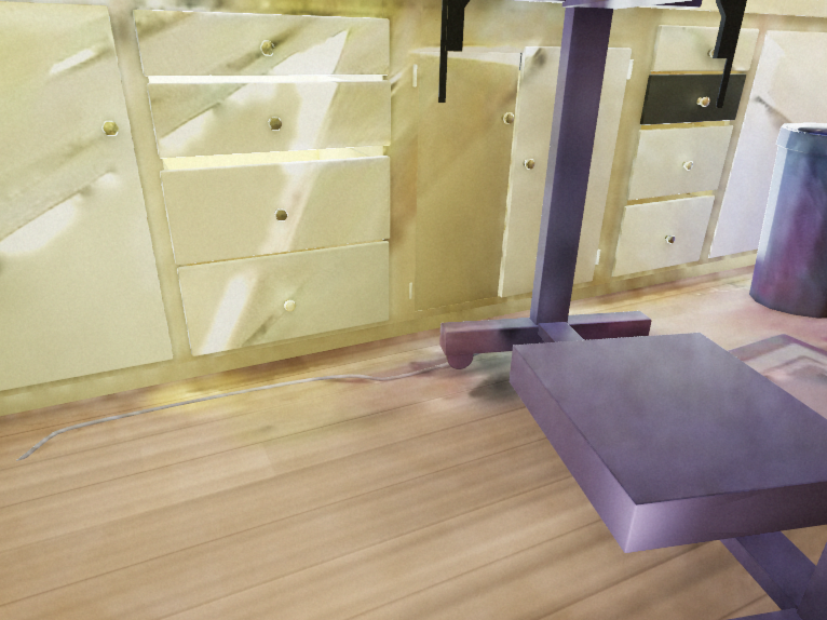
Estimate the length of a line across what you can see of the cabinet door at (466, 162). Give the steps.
Real size ~ 64.9 cm
Edges: (462, 302), (470, 52)
Size in pixels = sqrt((470 - 462)**2 + (302 - 52)**2) = 250 px
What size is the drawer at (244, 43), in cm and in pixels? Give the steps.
Real size ~ 50.7 cm
Edges: (138, 43), (388, 43)
Size in pixels = 388 - 138 = 250 px
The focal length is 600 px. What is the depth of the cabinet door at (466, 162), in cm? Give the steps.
Distance from the camera = focal length * real size / size in pixels = 600 * 64.9 / 250 = 155.8 cm
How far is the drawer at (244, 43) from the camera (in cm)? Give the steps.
Distance from the camera = focal length * real size / size in pixels = 600 * 50.7 / 250 = 121.7 cm
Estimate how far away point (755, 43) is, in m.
1.806
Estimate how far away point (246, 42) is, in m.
1.197
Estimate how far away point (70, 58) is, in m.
1.090
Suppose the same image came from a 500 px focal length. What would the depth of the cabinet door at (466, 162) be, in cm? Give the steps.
Distance from the camera = focal length * real size / size in pixels = 500 * 64.9 / 250 = 129.8 cm
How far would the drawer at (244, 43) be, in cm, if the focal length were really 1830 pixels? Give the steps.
Distance from the camera = focal length * real size / size in pixels = 1830 * 50.7 / 250 = 371.1 cm
